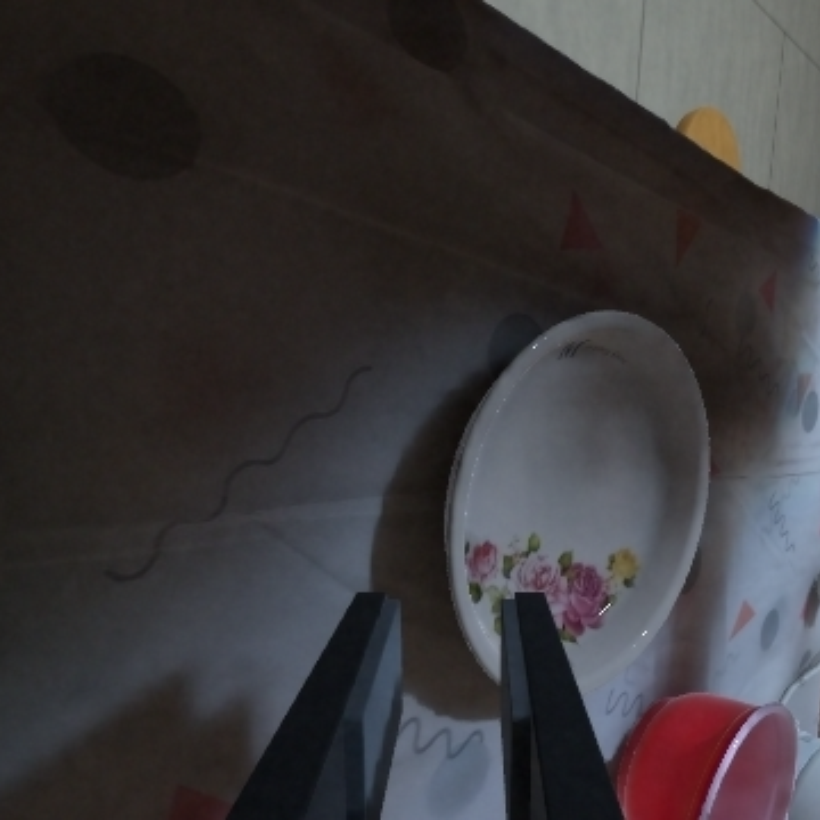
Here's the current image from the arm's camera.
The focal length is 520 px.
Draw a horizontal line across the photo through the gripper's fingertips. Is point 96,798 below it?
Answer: Yes.
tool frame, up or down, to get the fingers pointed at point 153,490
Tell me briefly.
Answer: Go up.
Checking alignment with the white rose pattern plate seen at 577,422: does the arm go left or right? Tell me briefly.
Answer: I'm going with right.
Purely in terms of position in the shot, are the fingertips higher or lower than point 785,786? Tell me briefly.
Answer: The fingertips are higher in the shot.
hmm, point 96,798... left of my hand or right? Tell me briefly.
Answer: For point 96,798, it's left.
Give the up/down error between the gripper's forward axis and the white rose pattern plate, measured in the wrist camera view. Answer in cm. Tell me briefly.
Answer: I'd say 3.5 centimetres up.
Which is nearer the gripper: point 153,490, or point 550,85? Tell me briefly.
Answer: The closer one is point 153,490.
